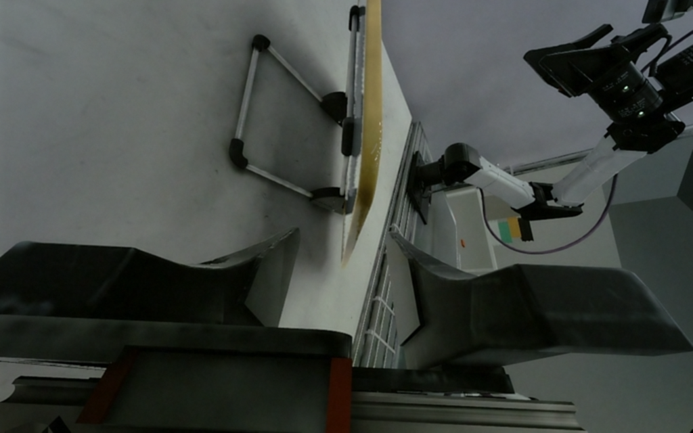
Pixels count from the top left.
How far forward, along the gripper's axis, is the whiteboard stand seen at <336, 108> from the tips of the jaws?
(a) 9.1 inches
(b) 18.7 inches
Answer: a
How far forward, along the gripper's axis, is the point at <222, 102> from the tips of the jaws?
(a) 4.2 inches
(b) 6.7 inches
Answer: a
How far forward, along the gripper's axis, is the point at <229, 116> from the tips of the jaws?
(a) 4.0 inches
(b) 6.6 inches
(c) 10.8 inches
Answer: a
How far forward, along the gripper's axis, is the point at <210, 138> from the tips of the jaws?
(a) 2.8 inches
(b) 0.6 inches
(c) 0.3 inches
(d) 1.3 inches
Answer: a
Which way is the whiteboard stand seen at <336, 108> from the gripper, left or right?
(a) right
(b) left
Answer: b
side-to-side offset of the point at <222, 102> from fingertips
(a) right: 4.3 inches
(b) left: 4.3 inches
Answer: b
